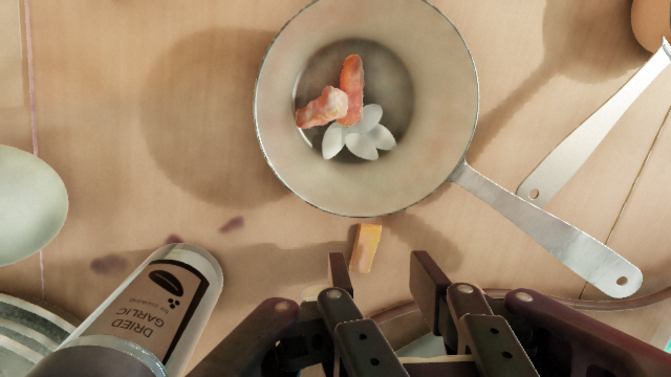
1. Estimate how far from the lens pixel (134, 288) is. Report lengths in inches.
5.5 inches.
2. Pixel (466, 109) to pixel (34, 334), how far in inches?
9.1 inches.
3. The small measuring cup @ (575, 154) from pixel (124, 179), distance in inches?
8.3 inches.
4. How far away from the viewer does the seed @ (372, 117) sit in inches?
6.4 inches.
5. How far away does the small measuring cup @ (575, 154) sit from the point where this was shot in inches?
6.0 inches.
6. depth from camera for pixel (34, 334)
Report lengths in inches.
6.9 inches.
